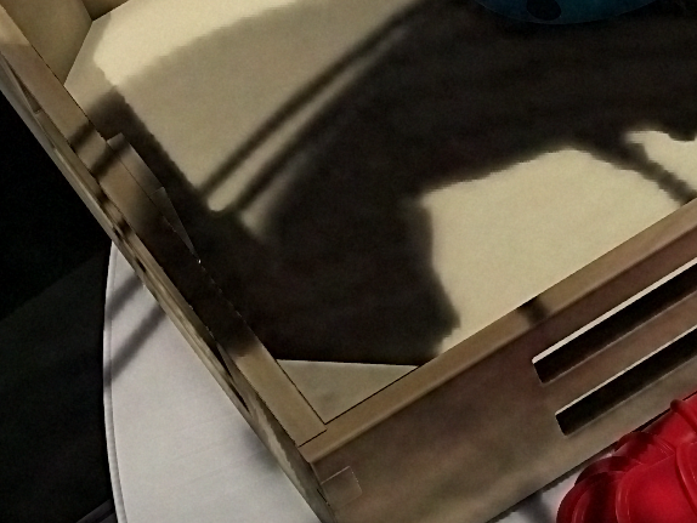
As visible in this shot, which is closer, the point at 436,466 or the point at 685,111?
the point at 436,466

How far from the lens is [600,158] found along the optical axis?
102.9 cm

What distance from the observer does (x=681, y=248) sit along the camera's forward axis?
926mm

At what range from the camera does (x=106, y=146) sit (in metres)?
1.021

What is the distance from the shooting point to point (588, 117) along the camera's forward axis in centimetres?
104.3

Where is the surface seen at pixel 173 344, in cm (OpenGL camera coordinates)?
(-5.0, -2.3, -103.6)

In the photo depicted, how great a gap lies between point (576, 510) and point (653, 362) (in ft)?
0.288

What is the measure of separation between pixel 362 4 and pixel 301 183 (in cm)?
7.7

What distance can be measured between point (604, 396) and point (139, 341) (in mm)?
157

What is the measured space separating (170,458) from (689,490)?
0.671ft

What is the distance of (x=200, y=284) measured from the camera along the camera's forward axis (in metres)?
0.968

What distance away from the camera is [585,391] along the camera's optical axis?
0.938 m

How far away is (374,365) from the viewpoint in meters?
0.925

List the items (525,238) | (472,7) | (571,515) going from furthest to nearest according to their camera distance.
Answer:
(472,7) → (525,238) → (571,515)

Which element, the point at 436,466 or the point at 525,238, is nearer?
the point at 436,466

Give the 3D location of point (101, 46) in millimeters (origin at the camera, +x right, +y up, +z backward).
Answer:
(-77, 67, -1138)

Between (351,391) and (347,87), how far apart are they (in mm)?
185

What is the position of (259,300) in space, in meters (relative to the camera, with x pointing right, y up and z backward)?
(-0.025, -0.011, -1.033)

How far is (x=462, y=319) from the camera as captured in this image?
100.1 centimetres

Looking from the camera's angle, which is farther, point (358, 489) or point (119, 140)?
point (119, 140)

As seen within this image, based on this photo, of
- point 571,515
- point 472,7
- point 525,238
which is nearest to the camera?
point 571,515

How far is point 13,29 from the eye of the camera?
107.3cm

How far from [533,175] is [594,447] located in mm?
111
